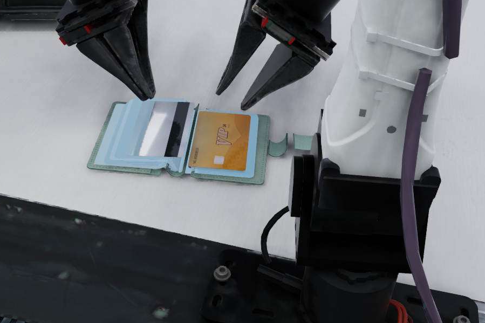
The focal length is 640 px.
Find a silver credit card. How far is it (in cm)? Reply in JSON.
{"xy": [165, 131], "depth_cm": 61.9}
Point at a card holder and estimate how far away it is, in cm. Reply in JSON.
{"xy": [127, 123], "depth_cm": 62.9}
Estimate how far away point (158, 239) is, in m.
0.534
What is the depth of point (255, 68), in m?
0.745
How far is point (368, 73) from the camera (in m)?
0.329
